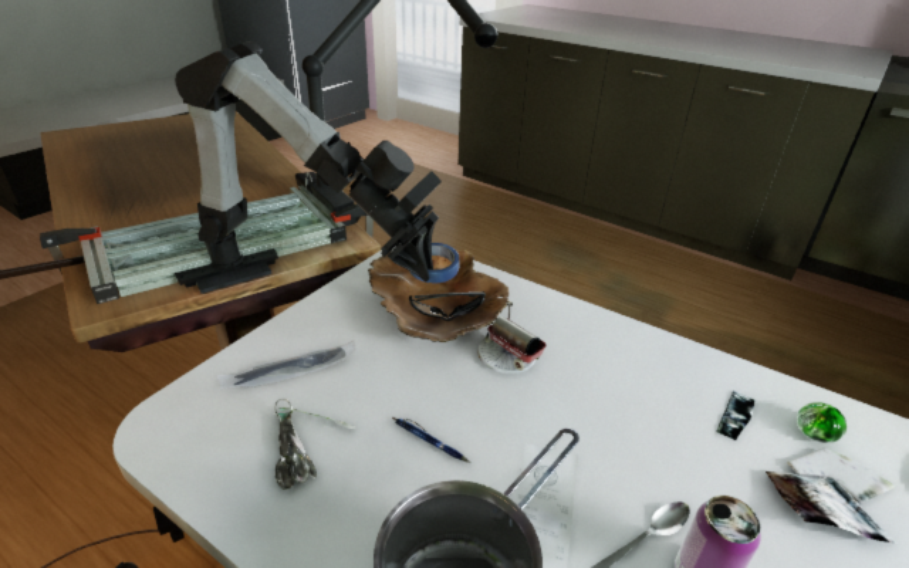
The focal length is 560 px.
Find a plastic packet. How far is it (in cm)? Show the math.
Position in the image: (327, 355)
Endpoints: (220, 385), (356, 350)
Apparent size = sqrt((356 - 220)^2 + (385 - 350)^2) = 140 px
Real size ≈ 22.4 cm
Distance = focal length * real size / apparent size = 560 * 22.4 / 140 = 89.6 cm
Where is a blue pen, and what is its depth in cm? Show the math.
Position in the image: (442, 445)
Endpoints: (398, 419), (471, 462)
Apparent size = sqrt((471 - 398)^2 + (462 - 419)^2) = 85 px
Real size ≈ 12.9 cm
Distance = focal length * real size / apparent size = 560 * 12.9 / 85 = 85.0 cm
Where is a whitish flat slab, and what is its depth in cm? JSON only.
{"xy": [861, 479], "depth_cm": 77.9}
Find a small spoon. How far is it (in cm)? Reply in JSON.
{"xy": [669, 523], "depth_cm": 72.1}
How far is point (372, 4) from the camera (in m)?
1.246
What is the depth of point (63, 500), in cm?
154.2
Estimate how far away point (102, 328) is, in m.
1.012
